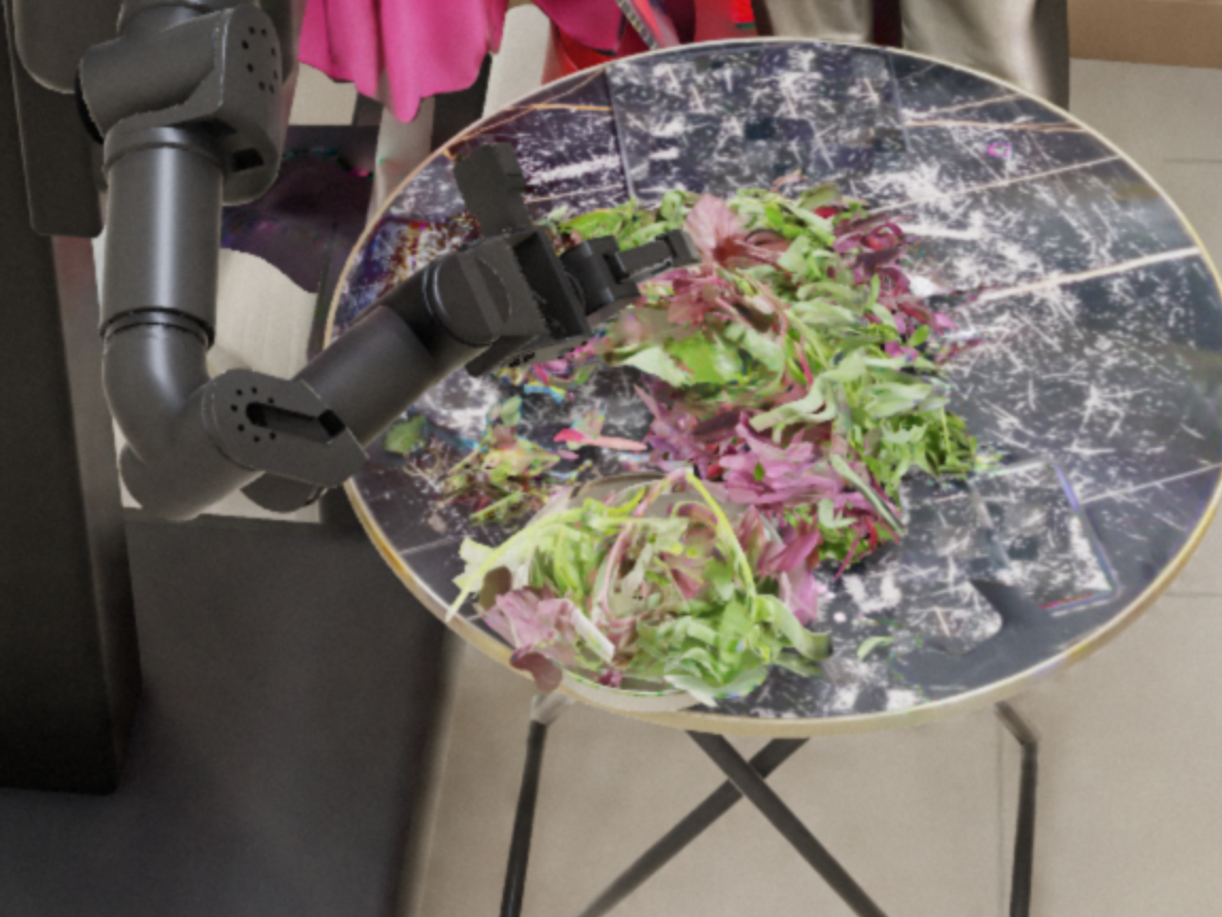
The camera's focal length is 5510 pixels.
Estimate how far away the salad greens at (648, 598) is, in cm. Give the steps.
True size ~ 25.2 cm
Endpoints: (502, 636), (803, 559)
Size in pixels = sqrt((803 - 502)**2 + (636 - 559)**2) = 311 px
Distance from the camera = focal length * true size / size in pixels = 5510 * 25.2 / 311 = 446.5 cm
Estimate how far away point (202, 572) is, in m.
5.234
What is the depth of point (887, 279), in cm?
476.9
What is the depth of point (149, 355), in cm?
396.3
